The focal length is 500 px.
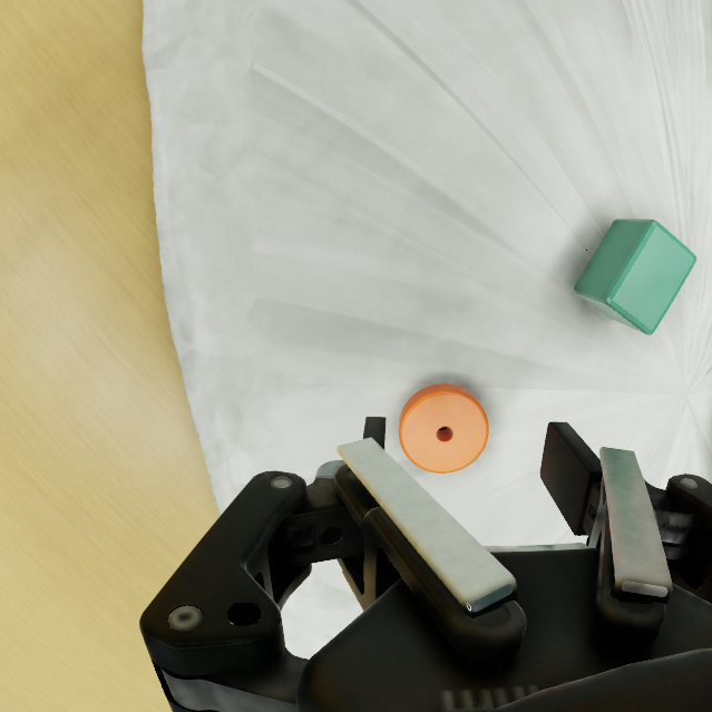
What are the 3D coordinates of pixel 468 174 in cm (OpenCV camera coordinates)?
(4.1, -6.9, 17.8)

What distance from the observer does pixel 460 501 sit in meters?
0.21

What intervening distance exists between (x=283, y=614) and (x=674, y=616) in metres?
0.21

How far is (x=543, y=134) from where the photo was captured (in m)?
0.17

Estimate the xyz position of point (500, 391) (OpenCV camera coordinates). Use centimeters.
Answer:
(5.9, 1.4, 19.8)

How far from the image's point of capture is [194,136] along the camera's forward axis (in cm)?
17.8

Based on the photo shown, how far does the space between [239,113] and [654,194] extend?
168mm

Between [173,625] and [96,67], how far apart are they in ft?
0.71

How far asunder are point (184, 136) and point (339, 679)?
18.9cm

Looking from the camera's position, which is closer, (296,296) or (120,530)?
(296,296)

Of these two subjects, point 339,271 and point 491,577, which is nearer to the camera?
point 491,577

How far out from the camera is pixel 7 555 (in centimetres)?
24.1

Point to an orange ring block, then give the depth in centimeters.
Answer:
(458, 401), 18.8 centimeters

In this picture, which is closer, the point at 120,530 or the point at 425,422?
the point at 425,422

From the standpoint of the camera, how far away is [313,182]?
0.597ft

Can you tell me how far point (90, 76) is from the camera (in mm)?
176

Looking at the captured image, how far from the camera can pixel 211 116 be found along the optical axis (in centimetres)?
17.6

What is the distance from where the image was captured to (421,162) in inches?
7.01
